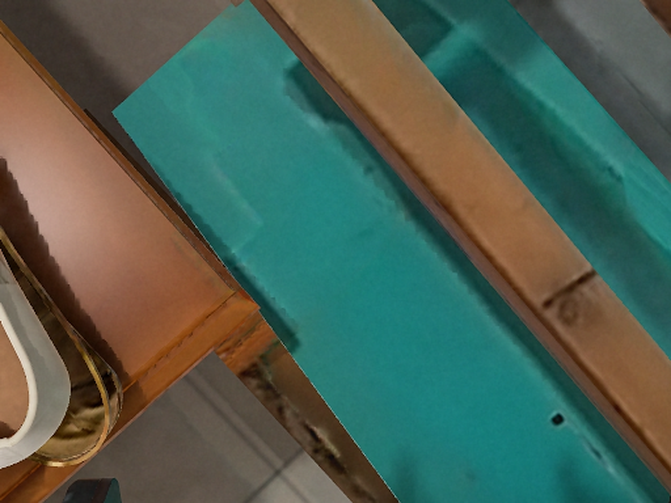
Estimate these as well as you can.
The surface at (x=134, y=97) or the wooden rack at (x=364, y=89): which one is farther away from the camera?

The farther one is the surface at (x=134, y=97).

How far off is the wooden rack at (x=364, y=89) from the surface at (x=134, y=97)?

Straight line: 25.3 cm.

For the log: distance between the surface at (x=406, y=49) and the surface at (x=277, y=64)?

About 22.3 cm.

